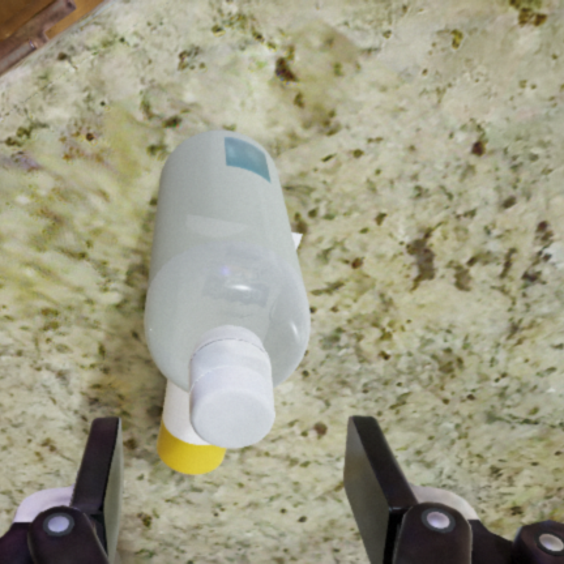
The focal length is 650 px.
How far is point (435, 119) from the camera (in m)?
0.305
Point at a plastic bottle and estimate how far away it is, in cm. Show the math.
Location: (213, 180)
Opposite edges: (150, 263), (297, 257)
Apparent span = sqrt((297 - 150)^2 + (263 - 257)^2) = 147 px
True span: about 5.3 cm
Distance = focal length * true span / apparent span = 650 * 5.3 / 147 = 23.4 cm
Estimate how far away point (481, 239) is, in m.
0.341
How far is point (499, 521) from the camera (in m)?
0.472
